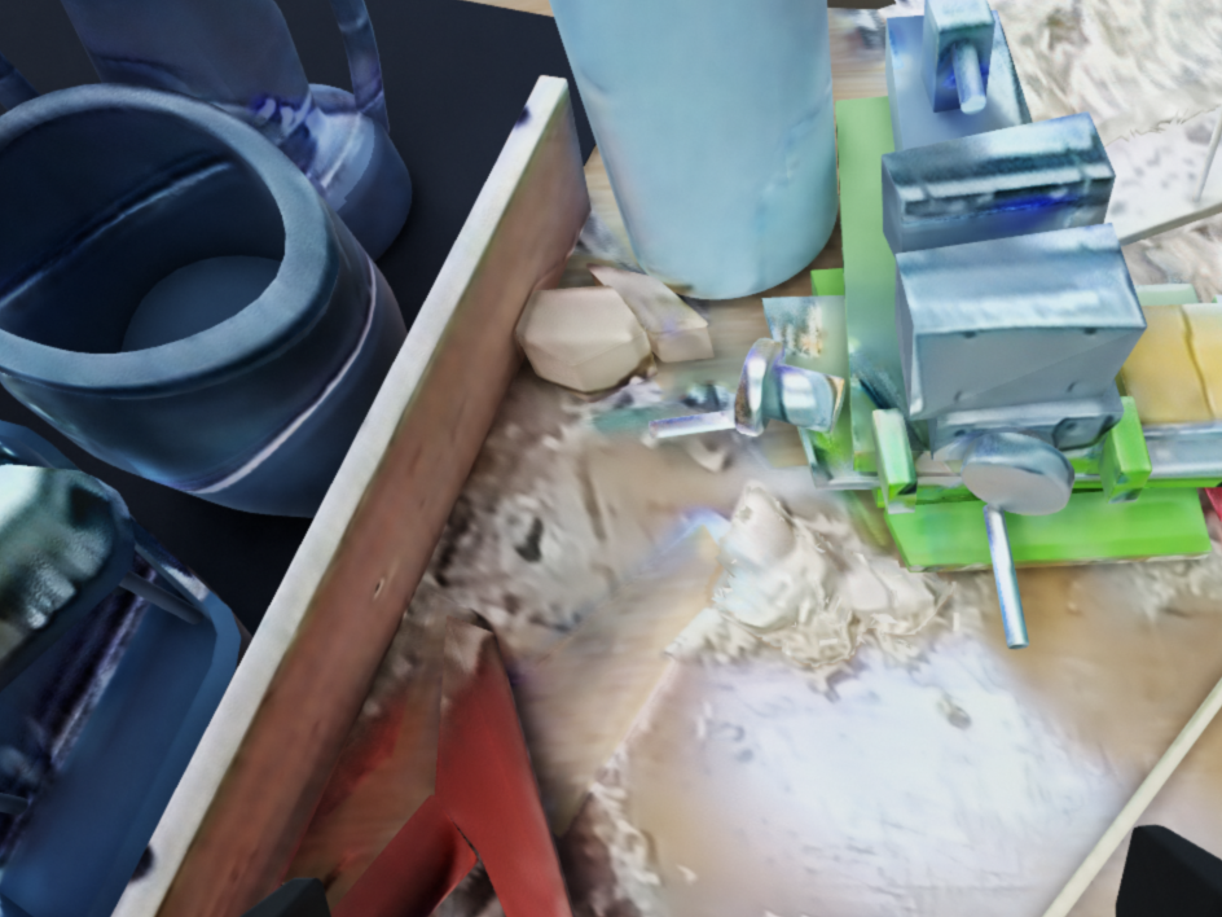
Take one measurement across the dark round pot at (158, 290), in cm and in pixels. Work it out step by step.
Real size ~ 14.3 cm
Edge pixels: (79, 446), (245, 121)
Size in pixels = sqrt((245 - 79)**2 + (446 - 121)**2) = 365 px
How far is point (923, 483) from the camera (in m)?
0.411
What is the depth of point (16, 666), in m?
0.296
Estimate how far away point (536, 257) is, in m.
0.458
